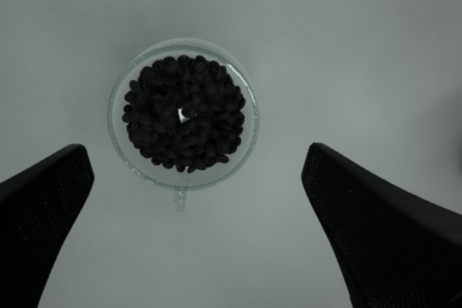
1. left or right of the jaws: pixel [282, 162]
right
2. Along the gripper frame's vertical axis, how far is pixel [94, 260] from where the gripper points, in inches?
8.1 in down
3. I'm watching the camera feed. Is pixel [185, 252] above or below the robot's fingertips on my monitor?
below
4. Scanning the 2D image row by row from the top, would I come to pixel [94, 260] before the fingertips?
no
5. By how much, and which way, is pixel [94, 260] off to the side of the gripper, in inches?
5.0 in left
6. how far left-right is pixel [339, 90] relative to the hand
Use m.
0.121 m right
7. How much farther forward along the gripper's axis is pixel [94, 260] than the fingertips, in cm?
about 7.7 cm
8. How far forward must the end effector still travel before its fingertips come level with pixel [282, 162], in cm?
about 9.7 cm
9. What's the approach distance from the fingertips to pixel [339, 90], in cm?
about 10.9 cm
